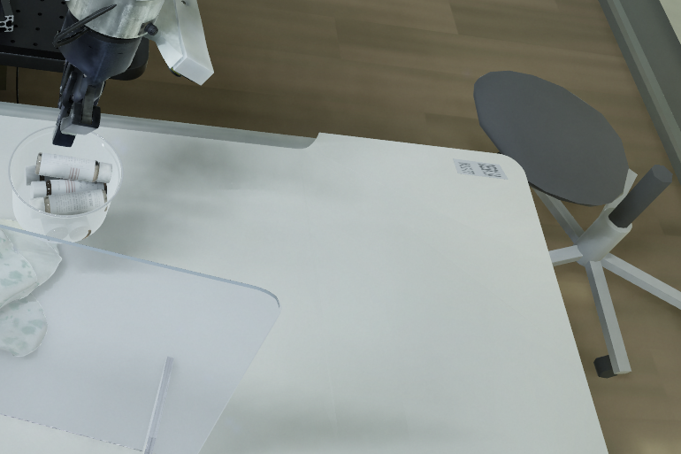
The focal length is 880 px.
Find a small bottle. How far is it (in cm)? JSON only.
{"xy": [80, 172], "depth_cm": 92.4}
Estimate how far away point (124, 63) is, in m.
0.863
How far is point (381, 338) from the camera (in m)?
1.069
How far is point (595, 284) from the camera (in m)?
1.994
